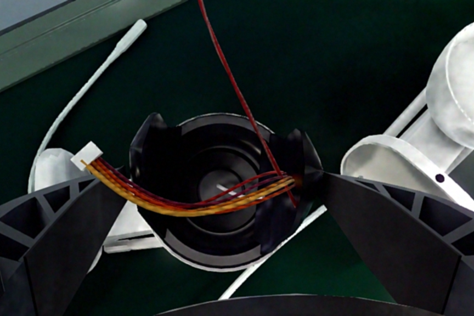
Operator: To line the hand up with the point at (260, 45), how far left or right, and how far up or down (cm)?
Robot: Right 4.0 centimeters, then up 5.0 centimeters
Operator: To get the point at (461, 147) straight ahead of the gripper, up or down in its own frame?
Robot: Down
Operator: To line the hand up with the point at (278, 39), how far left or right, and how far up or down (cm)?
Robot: Right 5.5 centimeters, then up 5.5 centimeters
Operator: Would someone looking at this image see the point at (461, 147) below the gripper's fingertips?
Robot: No
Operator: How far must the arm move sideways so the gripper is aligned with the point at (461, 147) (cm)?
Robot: Right 16.7 centimeters
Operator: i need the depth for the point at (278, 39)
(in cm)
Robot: 29.0 centimeters
